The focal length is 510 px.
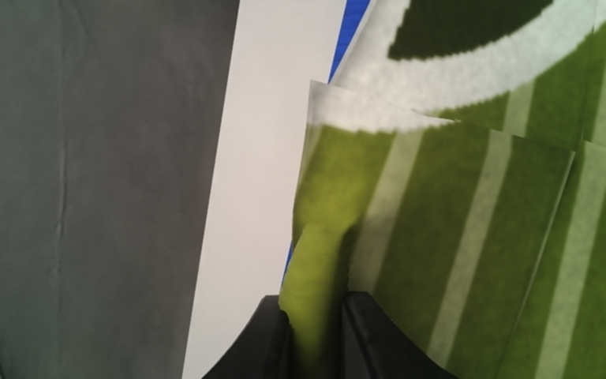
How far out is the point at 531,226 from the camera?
143 mm

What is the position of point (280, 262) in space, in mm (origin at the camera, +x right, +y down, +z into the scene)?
(-15, 50, 347)

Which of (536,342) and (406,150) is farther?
(536,342)

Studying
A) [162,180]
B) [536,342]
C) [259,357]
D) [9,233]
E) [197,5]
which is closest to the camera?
[259,357]

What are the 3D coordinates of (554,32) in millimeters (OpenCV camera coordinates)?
(71, -44, 144)

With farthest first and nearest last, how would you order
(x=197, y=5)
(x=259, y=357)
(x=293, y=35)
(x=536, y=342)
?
(x=197, y=5) > (x=293, y=35) > (x=536, y=342) > (x=259, y=357)

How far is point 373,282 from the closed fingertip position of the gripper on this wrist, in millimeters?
18

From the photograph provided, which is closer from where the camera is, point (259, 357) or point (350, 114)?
point (259, 357)

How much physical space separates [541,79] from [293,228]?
8.3 cm

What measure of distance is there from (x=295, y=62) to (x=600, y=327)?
0.831ft

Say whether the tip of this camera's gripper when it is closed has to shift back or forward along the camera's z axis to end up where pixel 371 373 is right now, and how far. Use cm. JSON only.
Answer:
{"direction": "back", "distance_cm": 3.9}

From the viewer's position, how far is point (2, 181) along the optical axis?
25.25 inches

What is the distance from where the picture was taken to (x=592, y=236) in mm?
147

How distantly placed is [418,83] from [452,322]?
0.067 m

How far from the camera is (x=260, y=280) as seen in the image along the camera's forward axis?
1.165 feet

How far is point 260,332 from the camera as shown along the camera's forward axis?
0.314 ft

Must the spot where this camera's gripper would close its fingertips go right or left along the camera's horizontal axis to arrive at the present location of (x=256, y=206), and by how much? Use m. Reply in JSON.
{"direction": "left", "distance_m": 0.036}

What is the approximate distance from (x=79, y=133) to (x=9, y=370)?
324 millimetres

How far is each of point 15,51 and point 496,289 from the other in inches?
26.89

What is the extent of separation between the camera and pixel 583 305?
0.148m

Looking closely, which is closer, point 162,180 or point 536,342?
point 536,342

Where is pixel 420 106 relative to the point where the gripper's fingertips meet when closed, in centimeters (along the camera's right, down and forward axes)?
(2.8, -5.5, 1.3)

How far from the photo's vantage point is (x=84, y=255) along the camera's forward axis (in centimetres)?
77.7

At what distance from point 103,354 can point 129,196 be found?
0.885 ft

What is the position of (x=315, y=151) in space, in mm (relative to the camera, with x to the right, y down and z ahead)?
(3, -9, 125)

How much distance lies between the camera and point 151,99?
897mm

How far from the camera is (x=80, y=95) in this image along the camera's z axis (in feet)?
2.403
